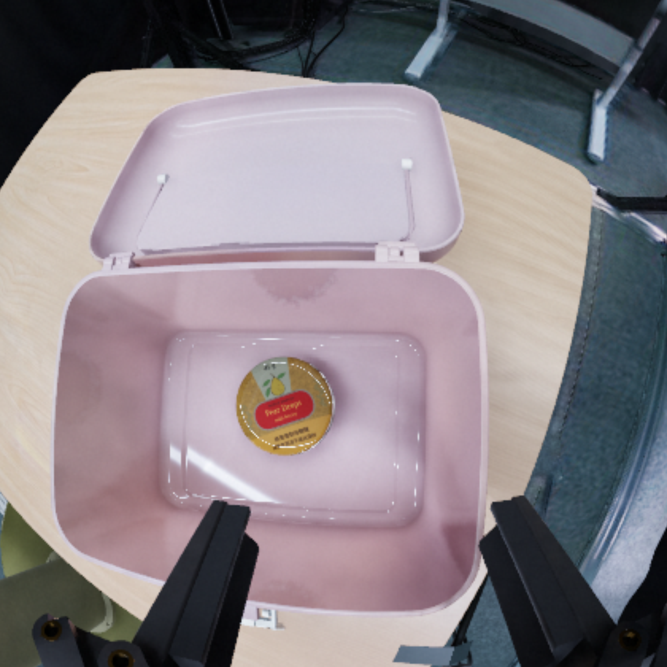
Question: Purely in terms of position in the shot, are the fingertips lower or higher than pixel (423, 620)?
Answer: higher

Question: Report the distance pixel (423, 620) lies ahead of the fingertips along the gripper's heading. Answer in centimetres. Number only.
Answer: 5.8

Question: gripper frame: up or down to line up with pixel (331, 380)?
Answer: down

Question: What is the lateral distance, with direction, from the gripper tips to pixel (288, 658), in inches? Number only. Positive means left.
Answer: 2.4

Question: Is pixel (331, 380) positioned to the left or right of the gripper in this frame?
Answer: left

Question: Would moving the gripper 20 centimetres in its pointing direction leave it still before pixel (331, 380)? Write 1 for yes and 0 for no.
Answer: 0

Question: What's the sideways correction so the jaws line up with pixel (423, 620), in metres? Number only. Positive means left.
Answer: -0.053

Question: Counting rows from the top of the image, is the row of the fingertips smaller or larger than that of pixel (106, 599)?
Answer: smaller

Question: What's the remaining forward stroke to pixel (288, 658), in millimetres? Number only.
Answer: 40

